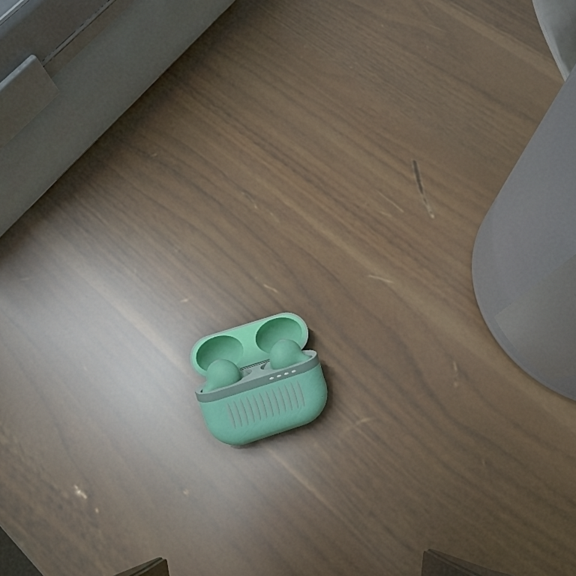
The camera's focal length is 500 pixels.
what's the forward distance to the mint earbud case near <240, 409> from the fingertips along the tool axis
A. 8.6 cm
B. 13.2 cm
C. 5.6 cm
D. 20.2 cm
A
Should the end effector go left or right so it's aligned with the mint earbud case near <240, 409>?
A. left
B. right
A
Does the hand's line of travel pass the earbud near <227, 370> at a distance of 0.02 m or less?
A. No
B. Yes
A
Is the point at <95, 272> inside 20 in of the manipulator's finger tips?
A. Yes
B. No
A
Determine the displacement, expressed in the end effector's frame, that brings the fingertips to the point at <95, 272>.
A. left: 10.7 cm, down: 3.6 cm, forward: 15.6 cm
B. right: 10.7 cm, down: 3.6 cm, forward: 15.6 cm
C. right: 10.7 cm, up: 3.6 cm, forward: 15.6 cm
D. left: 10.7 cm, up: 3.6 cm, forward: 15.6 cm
D
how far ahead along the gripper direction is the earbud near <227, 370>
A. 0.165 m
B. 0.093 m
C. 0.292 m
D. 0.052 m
B
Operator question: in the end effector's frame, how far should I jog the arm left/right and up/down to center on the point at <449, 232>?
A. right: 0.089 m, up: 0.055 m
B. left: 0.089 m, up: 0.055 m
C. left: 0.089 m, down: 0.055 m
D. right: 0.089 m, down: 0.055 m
A
